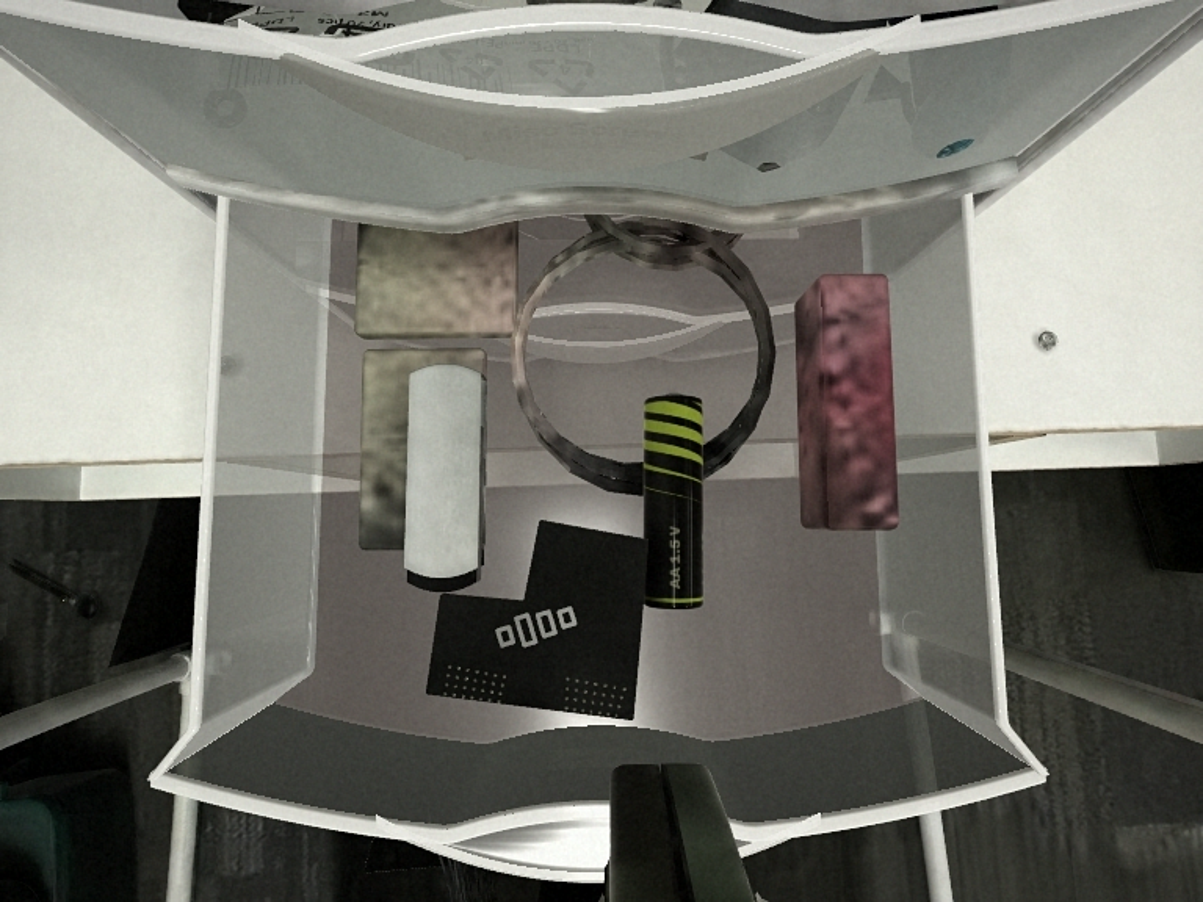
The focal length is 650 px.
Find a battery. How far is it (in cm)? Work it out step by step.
Location: (682, 575)
Edges: (673, 393), (673, 609)
Size in pixels = 609 - 393 = 216 px
Actual size ~ 4.9 cm
Distance from the camera = focal length * actual size / size in pixels = 650 * 4.9 / 216 = 14.7 cm
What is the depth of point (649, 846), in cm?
7.4
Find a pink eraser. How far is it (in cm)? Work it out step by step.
Location: (852, 445)
Edges: (842, 274), (849, 530)
Size in pixels = sqrt((849 - 842)**2 + (530 - 274)**2) = 256 px
Actual size ~ 5.9 cm
Distance from the camera = focal length * actual size / size in pixels = 650 * 5.9 / 256 = 15.0 cm
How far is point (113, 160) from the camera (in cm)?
24.6
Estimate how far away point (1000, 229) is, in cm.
24.3
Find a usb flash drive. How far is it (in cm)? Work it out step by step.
Location: (440, 447)
Edges: (442, 591), (449, 363)
Size in pixels = sqrt((449 - 442)**2 + (591 - 363)**2) = 228 px
Actual size ~ 5.4 cm
Distance from the camera = focal length * actual size / size in pixels = 650 * 5.4 / 228 = 15.4 cm
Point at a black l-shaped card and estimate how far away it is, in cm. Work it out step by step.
Location: (592, 597)
Edges: (438, 601), (641, 627)
Size in pixels = sqrt((641 - 438)**2 + (627 - 601)**2) = 205 px
Actual size ~ 4.6 cm
Distance from the camera = focal length * actual size / size in pixels = 650 * 4.6 / 205 = 14.6 cm
